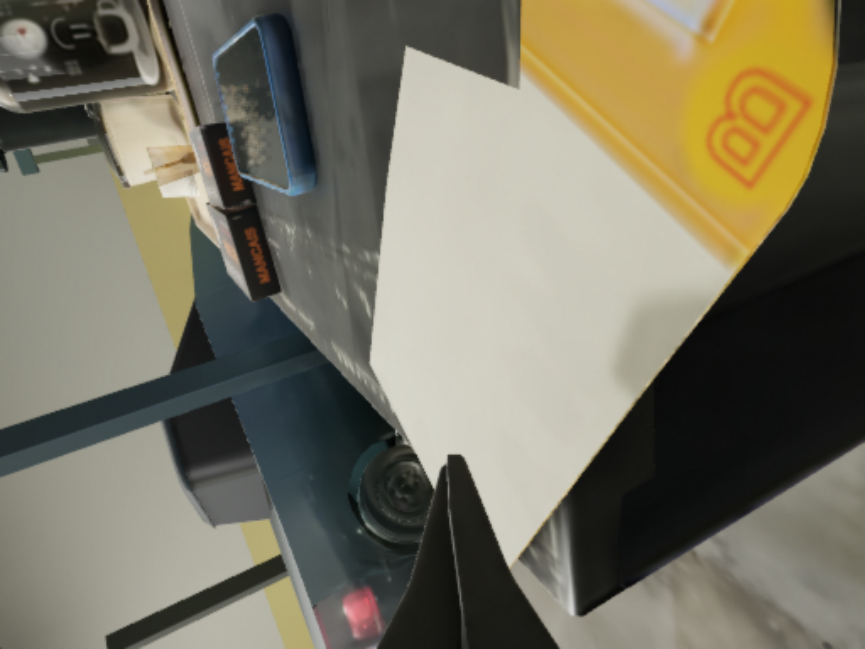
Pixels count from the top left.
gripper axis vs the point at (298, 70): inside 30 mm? No
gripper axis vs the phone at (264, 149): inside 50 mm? No
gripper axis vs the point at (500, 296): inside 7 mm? No
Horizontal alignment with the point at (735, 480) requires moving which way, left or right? Right
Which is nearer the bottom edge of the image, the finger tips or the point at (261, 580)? The point at (261, 580)
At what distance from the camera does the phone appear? Roughly 310 mm
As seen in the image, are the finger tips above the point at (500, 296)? No
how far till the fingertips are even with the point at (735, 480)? Roughly 44 mm
